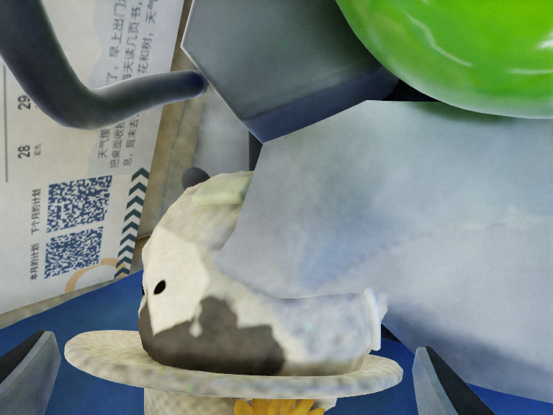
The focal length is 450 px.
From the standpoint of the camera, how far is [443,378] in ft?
0.30

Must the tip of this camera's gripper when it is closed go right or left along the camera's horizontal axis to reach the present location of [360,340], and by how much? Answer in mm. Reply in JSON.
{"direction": "right", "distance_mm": 27}

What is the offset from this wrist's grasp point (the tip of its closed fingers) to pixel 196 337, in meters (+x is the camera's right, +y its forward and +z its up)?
(-0.005, -0.020, 0.011)

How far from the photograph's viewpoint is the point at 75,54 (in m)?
0.10

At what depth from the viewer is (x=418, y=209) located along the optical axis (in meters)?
0.09

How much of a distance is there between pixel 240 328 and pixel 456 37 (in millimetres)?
59

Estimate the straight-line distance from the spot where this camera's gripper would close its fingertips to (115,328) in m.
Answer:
0.09

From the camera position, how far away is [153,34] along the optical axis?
0.11m

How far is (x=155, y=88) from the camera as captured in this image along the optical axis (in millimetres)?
82

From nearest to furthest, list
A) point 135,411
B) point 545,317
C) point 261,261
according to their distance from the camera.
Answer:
point 261,261, point 545,317, point 135,411

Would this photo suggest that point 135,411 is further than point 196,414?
Yes

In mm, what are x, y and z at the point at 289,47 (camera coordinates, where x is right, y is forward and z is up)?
(3, 93, 33)

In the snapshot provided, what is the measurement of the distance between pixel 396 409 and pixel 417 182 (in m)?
0.10

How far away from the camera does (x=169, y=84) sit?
0.09m

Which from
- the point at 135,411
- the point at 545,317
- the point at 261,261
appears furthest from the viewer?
the point at 135,411

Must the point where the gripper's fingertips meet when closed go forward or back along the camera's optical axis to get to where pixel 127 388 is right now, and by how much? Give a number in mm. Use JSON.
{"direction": "forward", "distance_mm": 48}

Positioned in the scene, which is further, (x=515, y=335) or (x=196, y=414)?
(x=515, y=335)

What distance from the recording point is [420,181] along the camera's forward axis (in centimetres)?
8.8

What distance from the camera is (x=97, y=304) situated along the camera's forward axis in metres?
0.19

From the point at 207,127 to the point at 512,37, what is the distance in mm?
122

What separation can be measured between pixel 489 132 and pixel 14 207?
4.60 inches

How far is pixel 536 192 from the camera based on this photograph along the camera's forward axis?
9.2 centimetres

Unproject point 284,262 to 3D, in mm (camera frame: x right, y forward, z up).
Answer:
(1, 81, -10)

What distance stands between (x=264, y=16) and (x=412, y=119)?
36mm

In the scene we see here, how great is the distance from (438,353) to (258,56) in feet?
0.31

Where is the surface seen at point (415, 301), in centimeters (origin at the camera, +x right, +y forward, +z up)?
(3.3, 10.9, -2.3)
